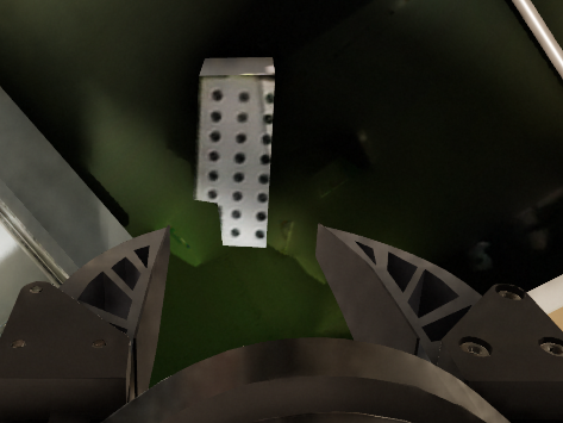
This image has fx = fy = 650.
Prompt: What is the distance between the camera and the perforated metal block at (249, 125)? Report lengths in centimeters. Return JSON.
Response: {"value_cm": 25.0}

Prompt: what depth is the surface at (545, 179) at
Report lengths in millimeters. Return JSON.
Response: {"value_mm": 302}

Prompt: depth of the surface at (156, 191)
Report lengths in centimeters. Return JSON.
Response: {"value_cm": 29.7}

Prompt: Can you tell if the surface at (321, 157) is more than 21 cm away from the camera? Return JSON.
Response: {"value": true}

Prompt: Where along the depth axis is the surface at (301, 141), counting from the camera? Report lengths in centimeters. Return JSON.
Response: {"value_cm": 29.0}

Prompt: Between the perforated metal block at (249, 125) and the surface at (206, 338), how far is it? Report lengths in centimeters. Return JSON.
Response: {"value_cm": 13.0}

